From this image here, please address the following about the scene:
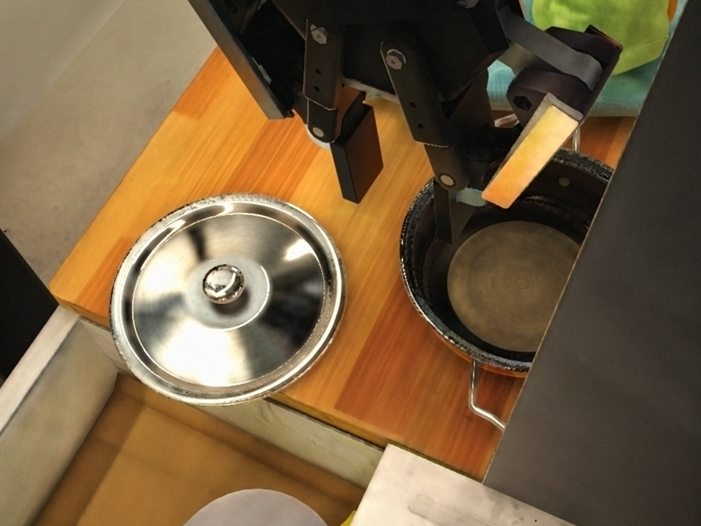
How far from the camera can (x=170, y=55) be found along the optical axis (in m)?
1.217

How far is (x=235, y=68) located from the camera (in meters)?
0.304

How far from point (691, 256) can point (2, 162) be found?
44.18 inches

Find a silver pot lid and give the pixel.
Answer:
(230, 338)

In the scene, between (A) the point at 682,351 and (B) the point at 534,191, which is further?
(B) the point at 534,191

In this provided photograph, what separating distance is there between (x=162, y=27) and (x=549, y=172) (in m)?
0.996

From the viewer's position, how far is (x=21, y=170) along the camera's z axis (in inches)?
44.61

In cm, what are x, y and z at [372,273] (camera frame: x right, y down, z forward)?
(0.9, 0.4, 36.5)

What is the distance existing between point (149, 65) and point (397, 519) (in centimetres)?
101.1

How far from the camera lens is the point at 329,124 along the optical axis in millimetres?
304

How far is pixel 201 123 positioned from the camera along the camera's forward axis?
1.351 feet

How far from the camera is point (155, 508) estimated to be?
40.7 cm

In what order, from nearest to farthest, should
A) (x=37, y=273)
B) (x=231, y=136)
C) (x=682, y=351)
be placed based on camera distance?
(x=682, y=351) < (x=231, y=136) < (x=37, y=273)

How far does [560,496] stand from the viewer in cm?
29.0

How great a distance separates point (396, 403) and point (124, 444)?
0.510 feet

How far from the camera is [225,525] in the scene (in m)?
0.160

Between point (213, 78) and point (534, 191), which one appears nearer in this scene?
point (534, 191)

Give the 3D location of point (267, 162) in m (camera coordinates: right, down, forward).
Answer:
(-0.038, -0.046, 0.398)
